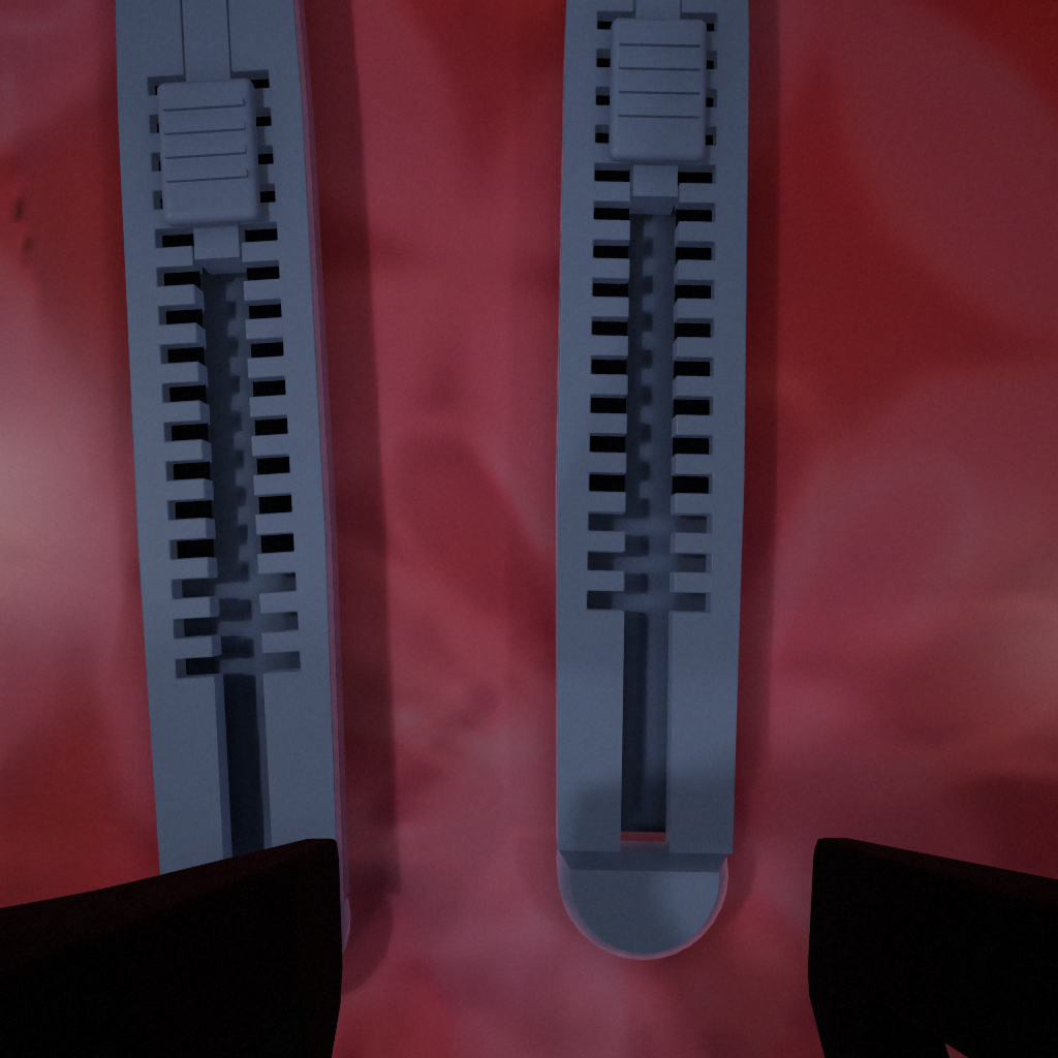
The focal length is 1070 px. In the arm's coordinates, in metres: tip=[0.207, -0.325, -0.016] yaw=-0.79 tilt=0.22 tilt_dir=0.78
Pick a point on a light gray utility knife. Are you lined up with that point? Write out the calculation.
Light gray utility knife: pixel (653, 290)
Going straight down, the gripper lands at: (561, 811)
Gap right in the picture ~ 0.012 m
Gap up in the picture ~ 0.066 m
Picture right, in the arm's axes = (cos(yaw), sin(yaw)) = (cos(-0.79), sin(-0.79)) = (0.704, -0.710)
Picture up, in the arm's axes = (-sin(yaw), cos(yaw)) = (0.710, 0.704)
Move = gap right * picture right + gap up * picture up = 0.012 * (0.704, -0.710) + 0.066 * (0.710, 0.704) = (0.055, 0.038) m
Goal = tip + move = (0.207, -0.325) + (0.055, 0.038) = (0.262, -0.287) m
Distance to move = sqrt(0.055**2 + 0.038**2) = 0.067 m
Lined up (within 0.02 m)? 0.067 >= 0.02, so no
